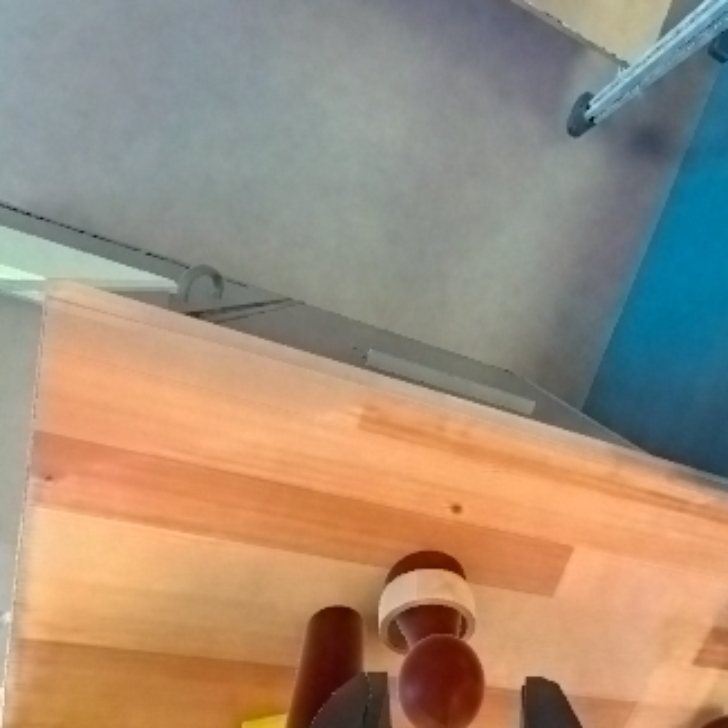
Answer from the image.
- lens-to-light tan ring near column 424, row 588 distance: 168mm
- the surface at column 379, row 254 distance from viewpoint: 705mm
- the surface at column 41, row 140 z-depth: 711mm
